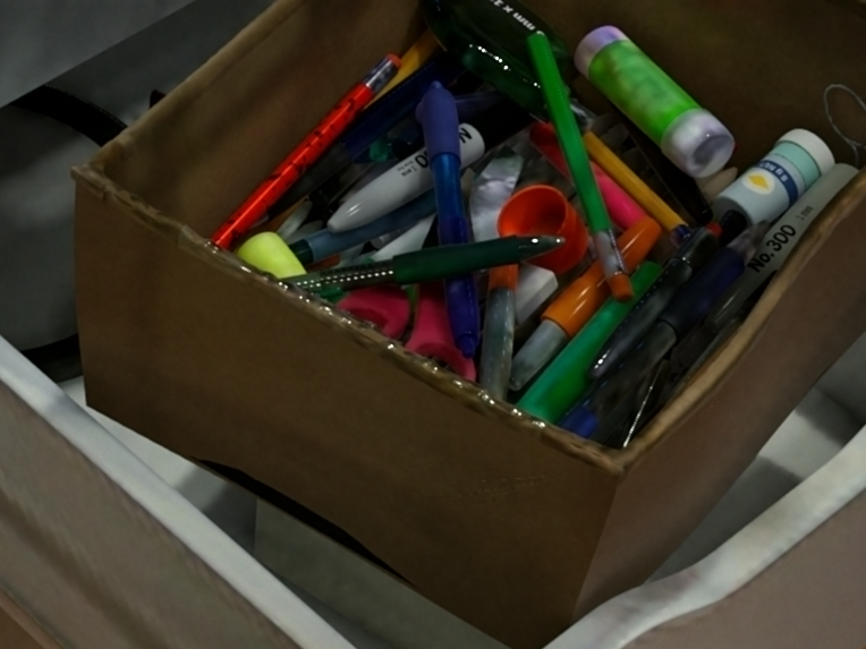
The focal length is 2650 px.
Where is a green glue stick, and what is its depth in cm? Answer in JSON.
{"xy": [654, 111], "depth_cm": 92.4}
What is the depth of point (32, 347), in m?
1.055
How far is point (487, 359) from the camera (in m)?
0.852
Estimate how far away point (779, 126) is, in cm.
95.0
